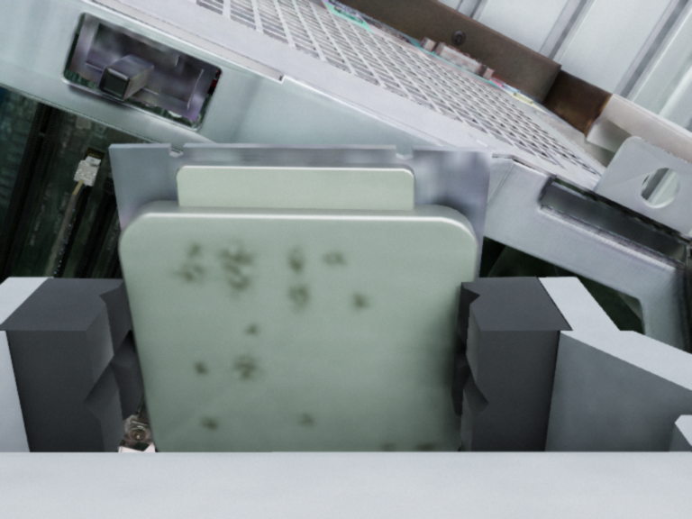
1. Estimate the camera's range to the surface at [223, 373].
3.6 inches
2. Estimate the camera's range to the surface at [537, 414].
3.0 inches
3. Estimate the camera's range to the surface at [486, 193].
3.3 inches
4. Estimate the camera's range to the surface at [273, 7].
6.3 inches
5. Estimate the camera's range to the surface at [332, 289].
3.3 inches
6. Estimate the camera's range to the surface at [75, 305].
3.0 inches
